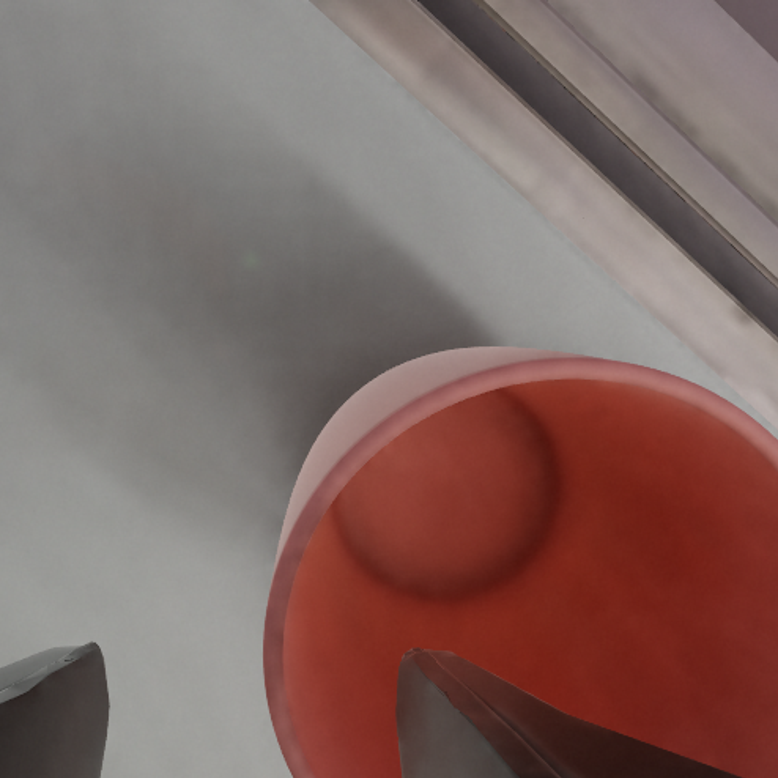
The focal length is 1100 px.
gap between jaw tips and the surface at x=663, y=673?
9.8 centimeters.
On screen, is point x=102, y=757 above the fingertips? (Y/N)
N.
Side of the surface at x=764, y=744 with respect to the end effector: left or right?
Right.
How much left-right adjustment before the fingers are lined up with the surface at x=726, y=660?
Right by 7.2 centimeters.
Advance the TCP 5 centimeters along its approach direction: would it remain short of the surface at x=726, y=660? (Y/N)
N.
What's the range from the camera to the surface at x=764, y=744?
15.5 centimeters.
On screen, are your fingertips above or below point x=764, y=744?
Above.
